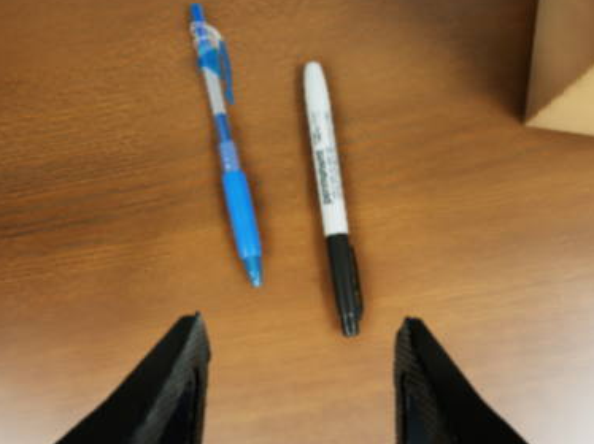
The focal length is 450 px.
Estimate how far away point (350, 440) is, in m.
0.220
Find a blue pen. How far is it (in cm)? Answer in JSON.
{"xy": [248, 248], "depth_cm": 21.6}
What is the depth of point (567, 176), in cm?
22.9
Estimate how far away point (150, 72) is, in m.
0.234
